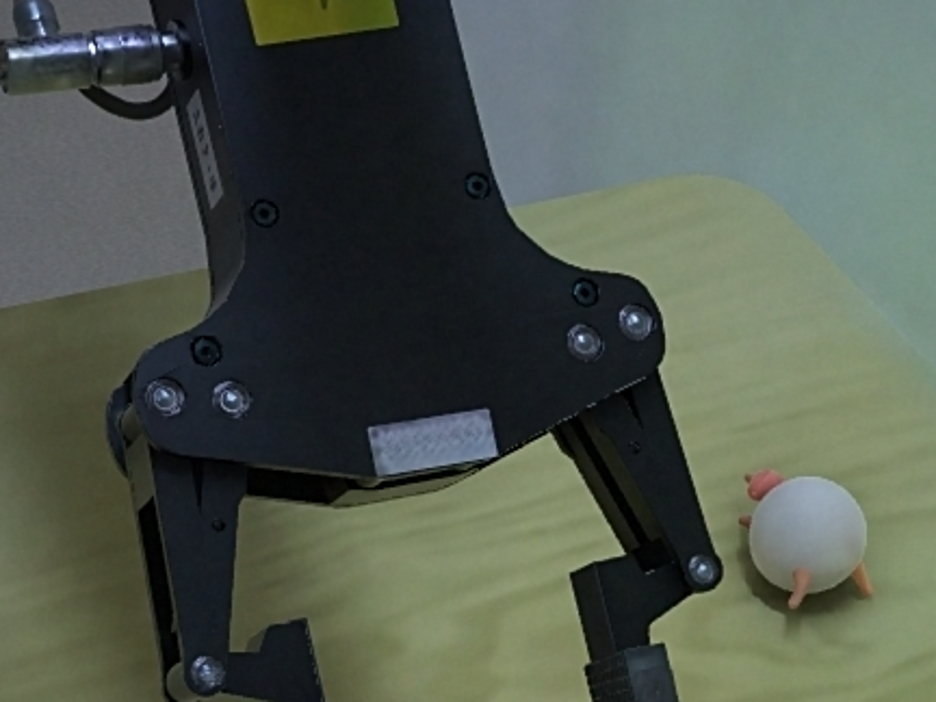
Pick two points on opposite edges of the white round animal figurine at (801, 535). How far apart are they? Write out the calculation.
True span ≈ 2.7 cm
Edge pixels: (750, 544), (866, 524)
Span in pixels = √((866 - 750)² + (544 - 524)²) = 118 px
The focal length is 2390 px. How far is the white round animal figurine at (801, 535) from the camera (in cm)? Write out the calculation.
Distance from the camera = focal length · true span / span in pixels = 2390 · 2.7 / 118 = 54.7 cm
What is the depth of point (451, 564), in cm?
55.3
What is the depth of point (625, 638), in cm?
39.4
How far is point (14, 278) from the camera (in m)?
1.819
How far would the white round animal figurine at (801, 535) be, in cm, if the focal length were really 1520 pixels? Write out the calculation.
Distance from the camera = focal length · true span / span in pixels = 1520 · 2.7 / 118 = 34.8 cm
